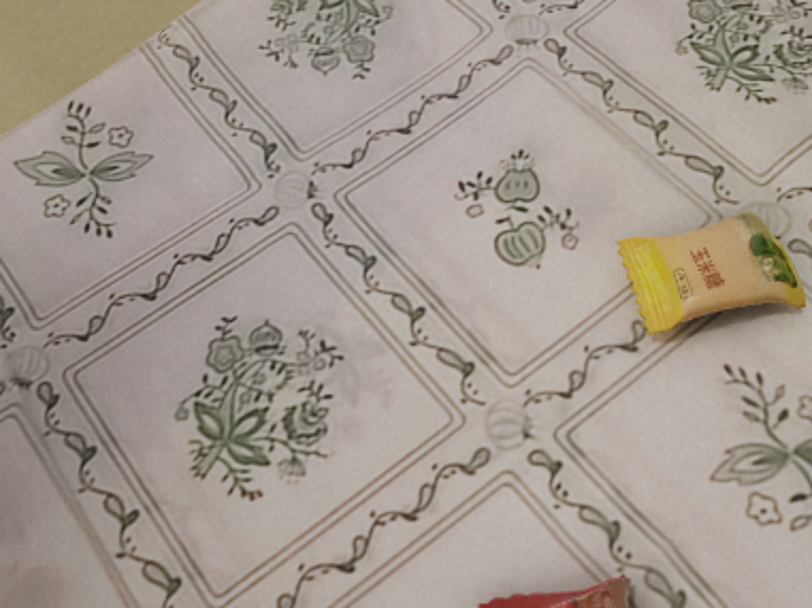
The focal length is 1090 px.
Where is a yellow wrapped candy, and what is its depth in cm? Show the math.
Position in the image: (691, 284)
Edge pixels: (633, 290), (788, 256)
Size in the image = sqrt((788 - 633)**2 + (290 - 256)**2) = 159 px
Actual size ~ 4.1 cm
Distance = focal length * actual size / size in the image = 1090 * 4.1 / 159 = 28.1 cm
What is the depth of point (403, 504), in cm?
26.0
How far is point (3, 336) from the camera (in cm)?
29.9
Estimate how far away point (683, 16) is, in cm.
32.9
